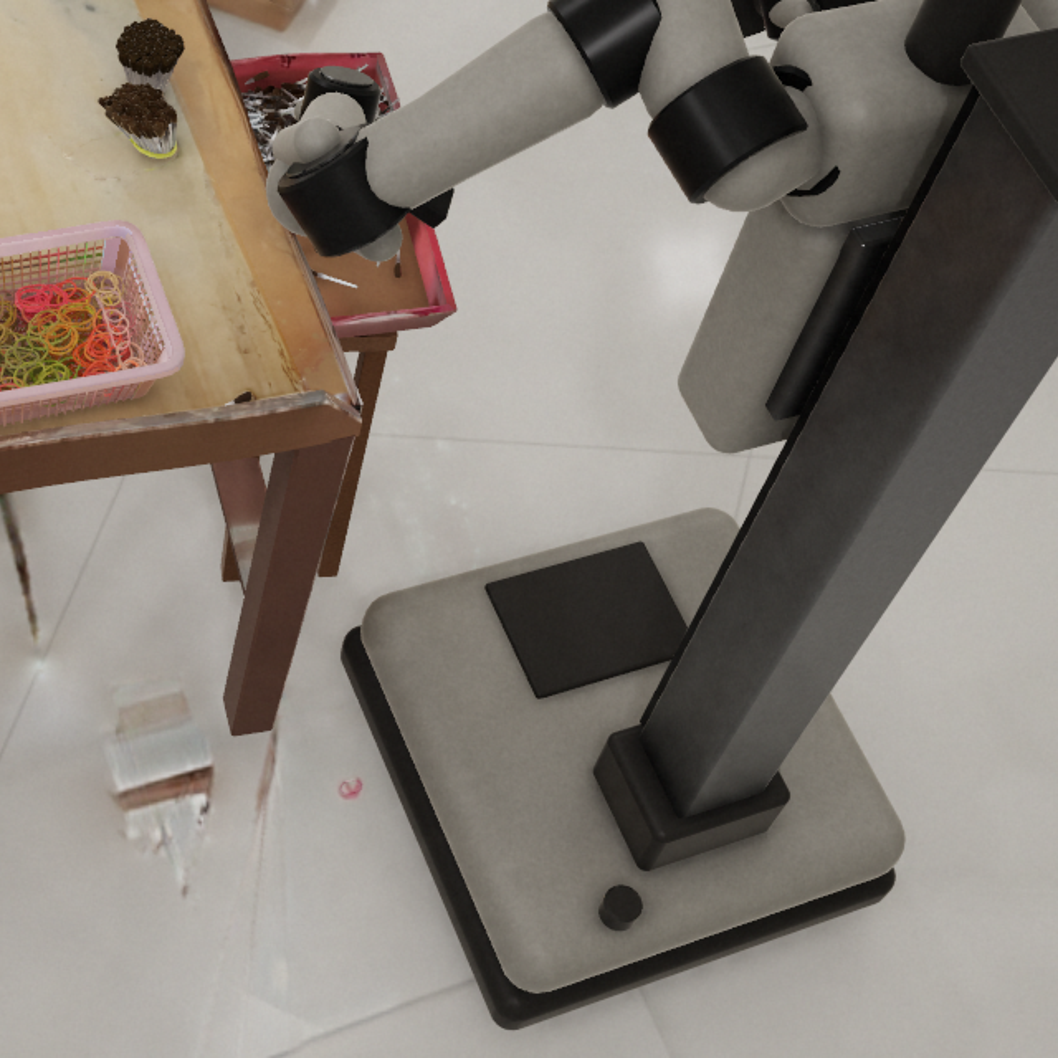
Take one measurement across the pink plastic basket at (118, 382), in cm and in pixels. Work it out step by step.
True size ~ 15.7 cm
Edge pixels: (5, 238), (42, 416)
Apparent size = sqrt((42 - 5)**2 + (416 - 238)**2) = 182 px
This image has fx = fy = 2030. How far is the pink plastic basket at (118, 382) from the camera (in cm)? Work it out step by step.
Distance from the camera = focal length * true size / apparent size = 2030 * 15.7 / 182 = 175.1 cm
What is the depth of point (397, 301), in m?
2.017
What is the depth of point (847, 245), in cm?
148.4
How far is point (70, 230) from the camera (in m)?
1.713
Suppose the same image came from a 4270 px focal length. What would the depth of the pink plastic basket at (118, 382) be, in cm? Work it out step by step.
Distance from the camera = focal length * true size / apparent size = 4270 * 15.7 / 182 = 368.3 cm
